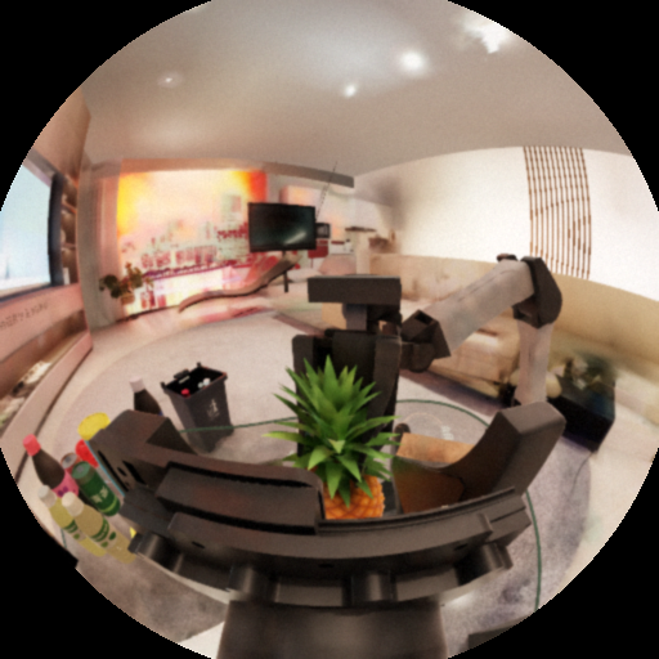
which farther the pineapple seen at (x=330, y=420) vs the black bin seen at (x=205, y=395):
the black bin
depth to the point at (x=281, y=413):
120.5cm
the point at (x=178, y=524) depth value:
2.3cm
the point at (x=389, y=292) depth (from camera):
21.6cm
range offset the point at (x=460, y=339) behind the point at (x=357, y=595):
27.1cm
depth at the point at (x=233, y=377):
156.8cm
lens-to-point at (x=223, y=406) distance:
96.1cm
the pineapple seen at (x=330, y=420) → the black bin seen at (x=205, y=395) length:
87.0cm
